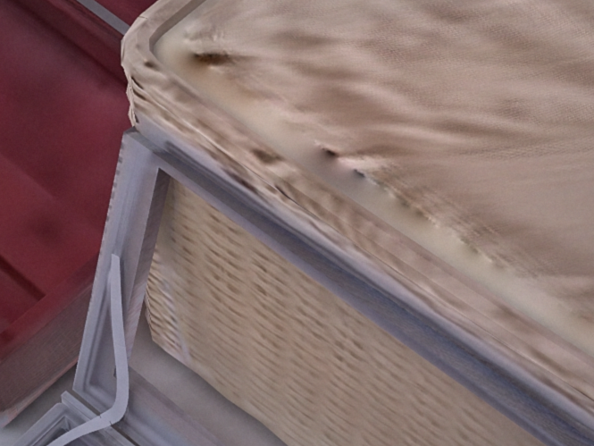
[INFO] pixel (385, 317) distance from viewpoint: 79.5 centimeters
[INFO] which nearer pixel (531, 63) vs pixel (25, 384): Pixel (531, 63)
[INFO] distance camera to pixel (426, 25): 84.3 centimeters
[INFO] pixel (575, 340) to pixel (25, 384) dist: 35.2 centimeters
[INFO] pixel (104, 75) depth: 110.9 centimeters
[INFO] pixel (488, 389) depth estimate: 77.4 centimeters
